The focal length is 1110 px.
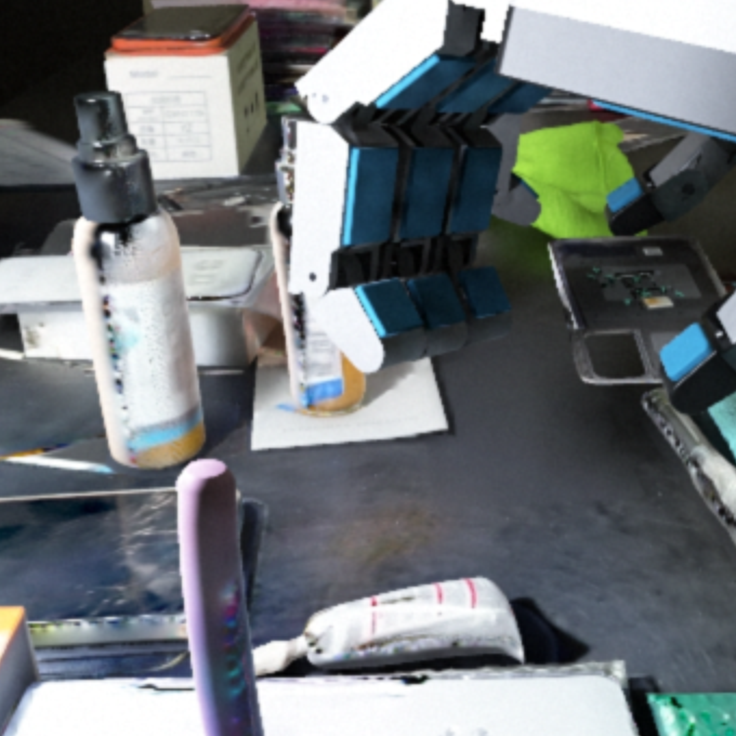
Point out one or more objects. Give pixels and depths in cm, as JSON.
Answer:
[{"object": "tall spray bottle", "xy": [167, 401], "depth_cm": 44.2}, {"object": "phone back cover", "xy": [693, 267], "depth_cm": 50.8}]

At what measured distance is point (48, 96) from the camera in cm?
114.5

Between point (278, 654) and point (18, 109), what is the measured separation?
89.0 centimetres

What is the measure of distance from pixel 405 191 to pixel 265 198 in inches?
16.46

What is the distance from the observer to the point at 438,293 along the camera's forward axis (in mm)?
386

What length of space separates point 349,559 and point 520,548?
61mm

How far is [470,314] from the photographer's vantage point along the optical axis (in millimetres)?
401

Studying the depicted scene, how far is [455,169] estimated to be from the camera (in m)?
0.394

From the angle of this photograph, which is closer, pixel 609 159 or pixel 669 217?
pixel 669 217

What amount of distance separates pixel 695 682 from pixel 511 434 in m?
0.158

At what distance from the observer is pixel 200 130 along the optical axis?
2.706 feet

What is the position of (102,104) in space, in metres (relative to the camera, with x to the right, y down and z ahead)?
(-0.096, -0.095, 0.401)

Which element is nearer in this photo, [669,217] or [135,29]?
[669,217]

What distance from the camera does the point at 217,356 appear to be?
0.539 metres

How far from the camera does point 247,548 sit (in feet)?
1.324

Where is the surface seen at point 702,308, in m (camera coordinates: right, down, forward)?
(0.142, -0.025, 0.467)

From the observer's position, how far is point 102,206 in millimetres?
411

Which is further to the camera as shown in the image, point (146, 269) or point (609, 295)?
point (609, 295)
